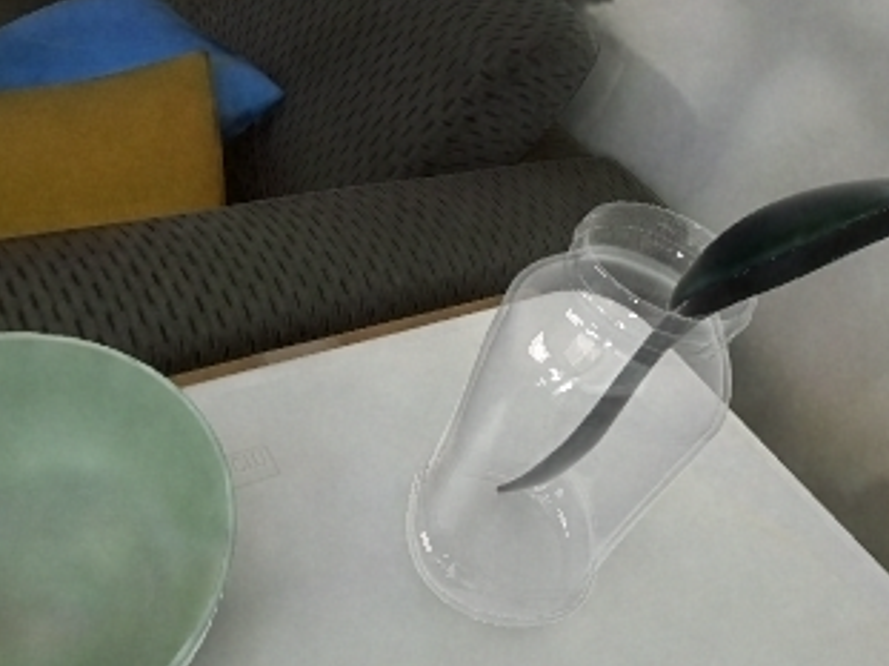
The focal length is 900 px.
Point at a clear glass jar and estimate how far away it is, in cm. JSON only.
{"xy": [530, 421], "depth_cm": 29.2}
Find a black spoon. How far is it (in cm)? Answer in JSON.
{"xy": [818, 221], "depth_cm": 20.9}
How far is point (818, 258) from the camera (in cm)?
26.3
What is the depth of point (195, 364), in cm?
54.3
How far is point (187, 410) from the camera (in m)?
0.309
